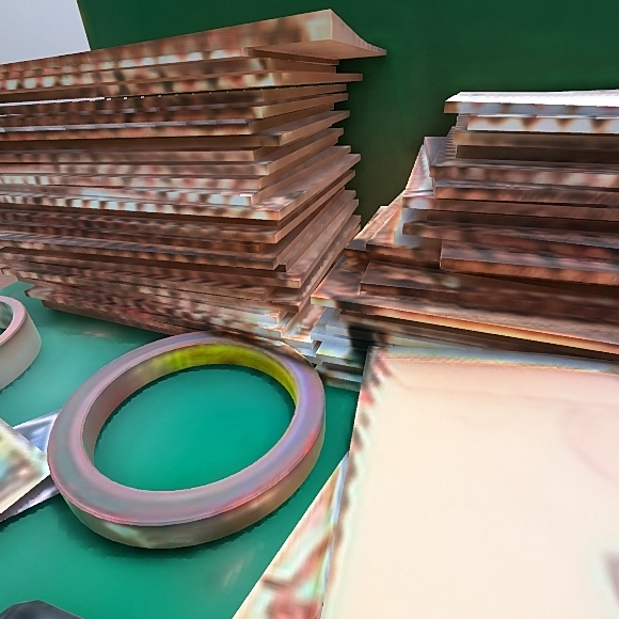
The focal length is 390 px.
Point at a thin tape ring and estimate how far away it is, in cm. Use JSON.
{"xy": [132, 513], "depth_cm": 11.0}
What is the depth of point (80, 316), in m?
0.232
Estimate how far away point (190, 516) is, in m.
0.109
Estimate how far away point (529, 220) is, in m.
0.138
